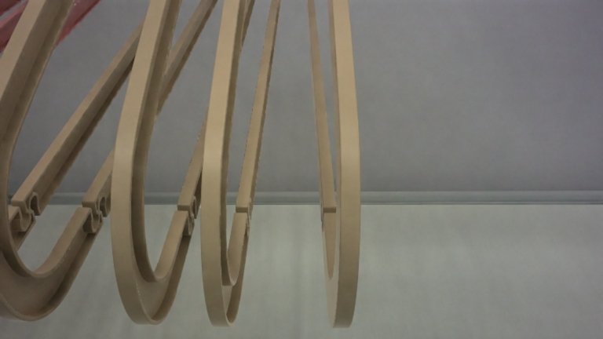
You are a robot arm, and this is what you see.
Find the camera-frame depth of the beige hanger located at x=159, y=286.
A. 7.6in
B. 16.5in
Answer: A
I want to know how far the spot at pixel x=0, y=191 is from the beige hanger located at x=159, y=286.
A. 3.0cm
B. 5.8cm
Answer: B
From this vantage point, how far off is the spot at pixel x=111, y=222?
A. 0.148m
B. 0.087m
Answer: A
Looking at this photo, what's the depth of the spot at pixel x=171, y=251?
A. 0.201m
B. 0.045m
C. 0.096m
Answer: A
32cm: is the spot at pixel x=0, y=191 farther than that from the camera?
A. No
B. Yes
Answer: A
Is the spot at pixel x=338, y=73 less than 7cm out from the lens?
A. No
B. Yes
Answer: A
